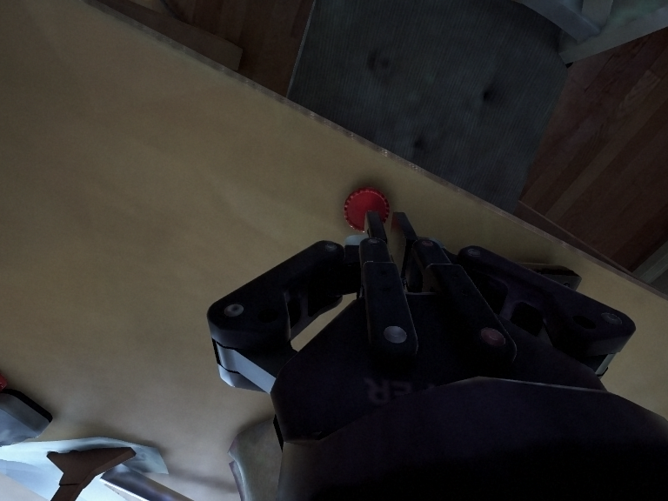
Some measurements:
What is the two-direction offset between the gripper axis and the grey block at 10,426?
Left: 0.356 m, down: 0.227 m
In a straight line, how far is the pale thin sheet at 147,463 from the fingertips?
Approx. 0.423 m
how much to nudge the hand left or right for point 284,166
Left: 0.062 m
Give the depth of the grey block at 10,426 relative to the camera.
Approx. 0.299 m
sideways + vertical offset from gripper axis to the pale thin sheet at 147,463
Left: 0.262 m, down: 0.330 m
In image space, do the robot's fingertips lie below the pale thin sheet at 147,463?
No
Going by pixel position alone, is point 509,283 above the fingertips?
No
